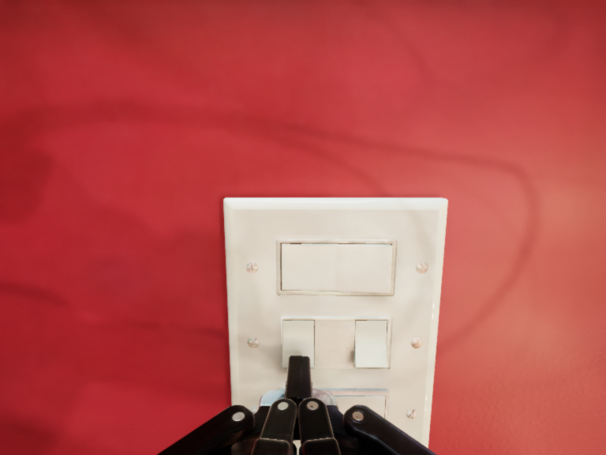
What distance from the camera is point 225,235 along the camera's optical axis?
17.6 centimetres

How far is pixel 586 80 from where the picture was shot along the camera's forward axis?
16.9 cm

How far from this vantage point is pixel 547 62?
0.17m

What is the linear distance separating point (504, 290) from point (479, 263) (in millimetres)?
24

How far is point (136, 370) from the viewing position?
0.639ft

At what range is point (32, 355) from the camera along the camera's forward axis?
0.19 m

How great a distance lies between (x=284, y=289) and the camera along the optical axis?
0.18 meters

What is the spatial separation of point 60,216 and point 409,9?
219 mm

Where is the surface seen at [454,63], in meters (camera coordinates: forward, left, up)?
(0.167, -0.079, 0.086)

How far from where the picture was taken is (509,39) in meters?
0.17

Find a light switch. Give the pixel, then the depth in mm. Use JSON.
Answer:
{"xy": [317, 267], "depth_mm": 176}

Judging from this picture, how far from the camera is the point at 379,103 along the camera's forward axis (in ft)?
0.56

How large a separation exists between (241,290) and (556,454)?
23.4 cm

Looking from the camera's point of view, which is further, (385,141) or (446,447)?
(446,447)

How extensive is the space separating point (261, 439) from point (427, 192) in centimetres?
14.3

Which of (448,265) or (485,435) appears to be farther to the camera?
(485,435)

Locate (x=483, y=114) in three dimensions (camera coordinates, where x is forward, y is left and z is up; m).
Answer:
(0.171, -0.097, 0.061)
